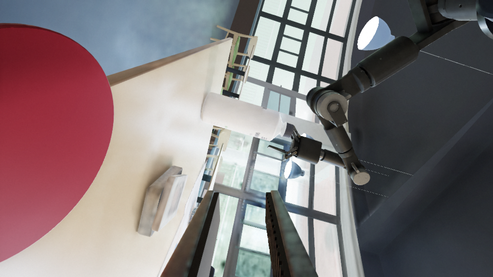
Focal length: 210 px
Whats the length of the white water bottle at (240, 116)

0.177 m

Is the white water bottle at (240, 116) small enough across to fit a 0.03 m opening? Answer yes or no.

no

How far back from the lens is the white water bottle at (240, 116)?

0.421 m

